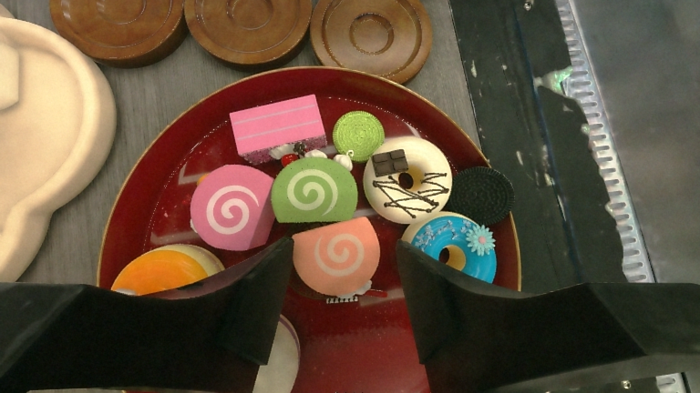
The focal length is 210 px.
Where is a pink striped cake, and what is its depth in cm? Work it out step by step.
Position in the image: (259, 142)
Edges: (236, 144), (322, 125)
Size in the image = √((322 − 236)² + (144 − 125)²) = 88 px
Real size ≈ 6.5 cm
Depth = focal length × real size / size in the image = 210 × 6.5 / 88 = 15.5 cm
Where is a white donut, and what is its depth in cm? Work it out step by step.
Position in the image: (416, 159)
Edges: (368, 199), (447, 160)
Size in the image = √((447 − 368)² + (199 − 160)²) = 88 px
Real size ≈ 6.6 cm
Depth = focal length × real size / size in the image = 210 × 6.6 / 88 = 15.8 cm
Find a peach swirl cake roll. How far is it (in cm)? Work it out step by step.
Position in the image: (348, 263)
Edges: (296, 270), (379, 255)
Size in the image = √((379 − 296)² + (270 − 255)²) = 84 px
Real size ≈ 5.7 cm
Depth = focal length × real size / size in the image = 210 × 5.7 / 84 = 14.2 cm
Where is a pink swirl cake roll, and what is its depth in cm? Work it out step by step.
Position in the image: (226, 214)
Edges: (228, 164), (228, 250)
Size in the image = 250 − 164 = 86 px
Real size ≈ 5.8 cm
Depth = focal length × real size / size in the image = 210 × 5.8 / 86 = 14.2 cm
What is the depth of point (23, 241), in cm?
15.7
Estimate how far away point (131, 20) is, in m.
0.19
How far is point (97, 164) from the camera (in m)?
0.17
